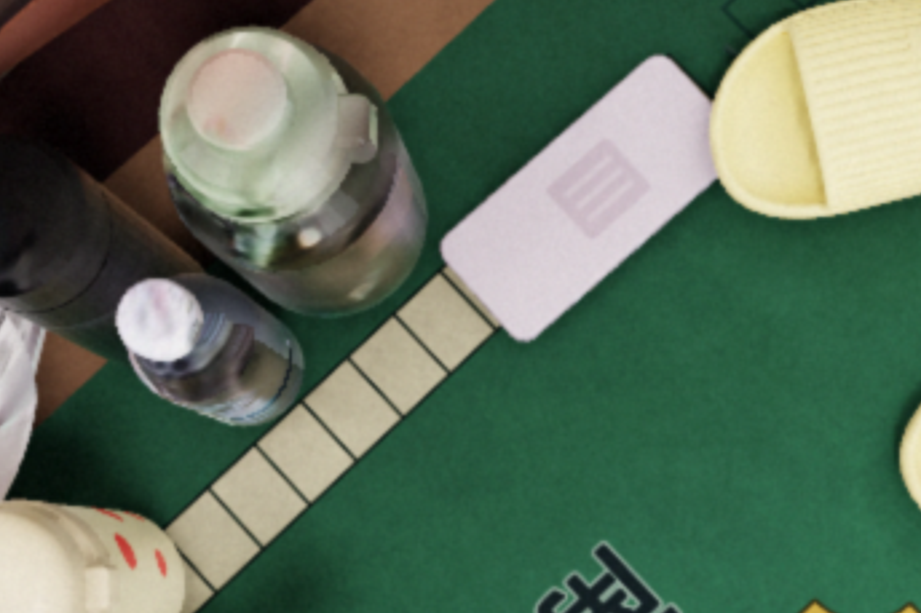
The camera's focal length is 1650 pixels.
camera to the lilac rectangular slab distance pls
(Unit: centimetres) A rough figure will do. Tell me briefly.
Maybe 82 cm.
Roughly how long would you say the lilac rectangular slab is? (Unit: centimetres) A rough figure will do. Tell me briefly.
close to 15 cm
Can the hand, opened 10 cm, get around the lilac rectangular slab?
yes
